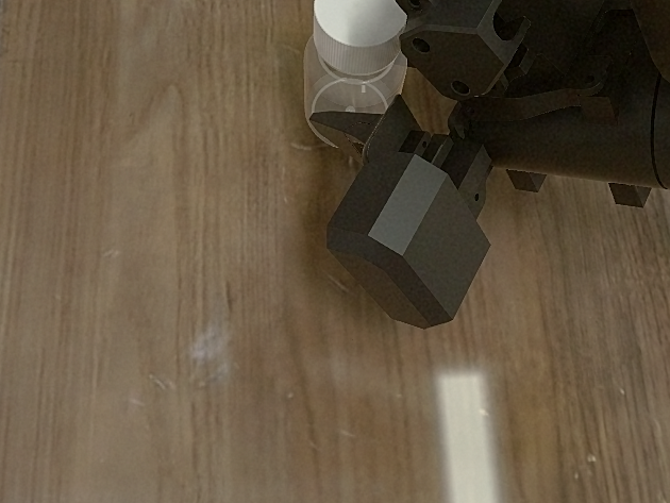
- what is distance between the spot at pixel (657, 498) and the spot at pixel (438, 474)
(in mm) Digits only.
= 95
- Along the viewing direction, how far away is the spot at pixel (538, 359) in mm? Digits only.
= 317
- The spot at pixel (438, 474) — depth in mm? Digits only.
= 300
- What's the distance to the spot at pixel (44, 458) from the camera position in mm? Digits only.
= 301
